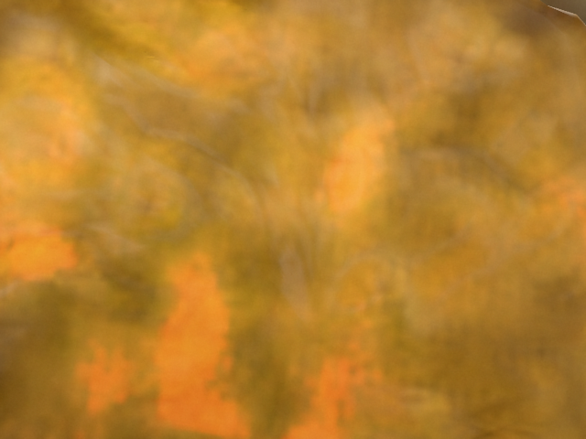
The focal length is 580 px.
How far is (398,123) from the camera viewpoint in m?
0.077

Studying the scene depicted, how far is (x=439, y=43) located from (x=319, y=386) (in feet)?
0.156

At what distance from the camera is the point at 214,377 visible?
0.072 metres

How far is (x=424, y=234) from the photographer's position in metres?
0.076

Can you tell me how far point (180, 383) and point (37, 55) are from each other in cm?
4.7

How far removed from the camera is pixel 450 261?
74mm

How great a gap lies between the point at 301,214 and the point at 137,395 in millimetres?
30

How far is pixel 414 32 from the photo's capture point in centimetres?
7.8

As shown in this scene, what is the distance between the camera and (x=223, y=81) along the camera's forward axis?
76 millimetres

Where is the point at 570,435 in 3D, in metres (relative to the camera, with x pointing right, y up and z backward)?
(0.034, -0.027, -0.073)

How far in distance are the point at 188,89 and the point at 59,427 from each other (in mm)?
44

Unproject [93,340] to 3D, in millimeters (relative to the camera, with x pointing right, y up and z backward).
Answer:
(-24, -15, -71)

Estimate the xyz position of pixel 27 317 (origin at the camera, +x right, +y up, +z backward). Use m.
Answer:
(-0.032, -0.012, -0.070)

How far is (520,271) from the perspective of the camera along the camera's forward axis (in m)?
0.074

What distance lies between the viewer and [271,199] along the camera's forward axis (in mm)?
75

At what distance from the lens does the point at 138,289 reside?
2.87 inches
